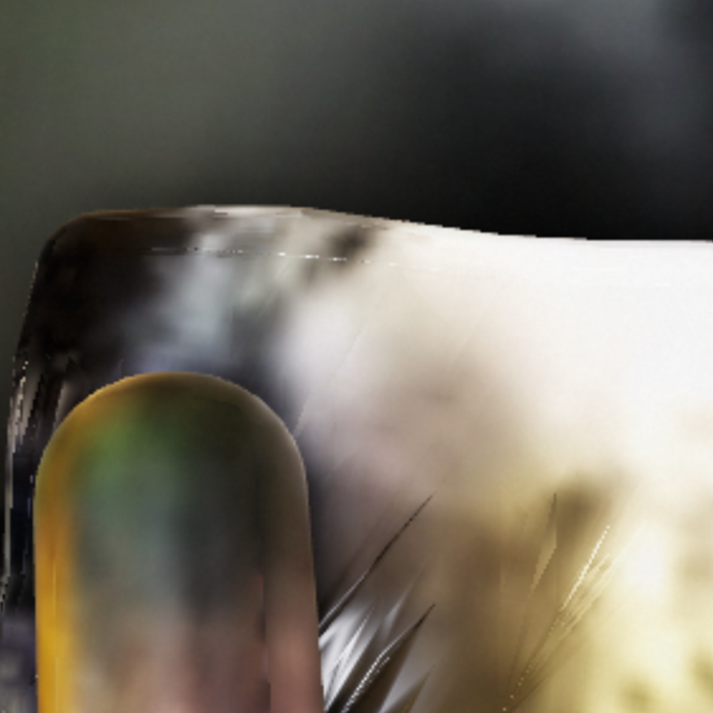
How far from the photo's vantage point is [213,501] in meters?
0.063

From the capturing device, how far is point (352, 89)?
0.302 feet

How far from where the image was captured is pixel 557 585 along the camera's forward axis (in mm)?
69

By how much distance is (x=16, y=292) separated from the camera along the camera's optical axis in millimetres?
90

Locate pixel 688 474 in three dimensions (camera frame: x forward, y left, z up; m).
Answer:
(0.070, -0.014, -0.005)

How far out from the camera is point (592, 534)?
0.070 m

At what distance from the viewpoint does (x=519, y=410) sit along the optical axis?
0.234ft

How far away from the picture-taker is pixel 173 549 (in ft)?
0.204

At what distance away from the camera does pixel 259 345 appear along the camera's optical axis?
0.240ft

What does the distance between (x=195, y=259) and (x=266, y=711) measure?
0.022 m

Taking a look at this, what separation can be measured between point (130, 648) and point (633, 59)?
47mm

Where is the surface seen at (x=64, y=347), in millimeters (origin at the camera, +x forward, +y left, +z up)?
(74, 13, 0)

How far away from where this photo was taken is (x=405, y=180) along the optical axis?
0.296 ft

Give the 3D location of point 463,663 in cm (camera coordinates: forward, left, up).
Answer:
(6.8, -0.4, -1.2)

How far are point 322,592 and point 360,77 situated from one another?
0.035 m
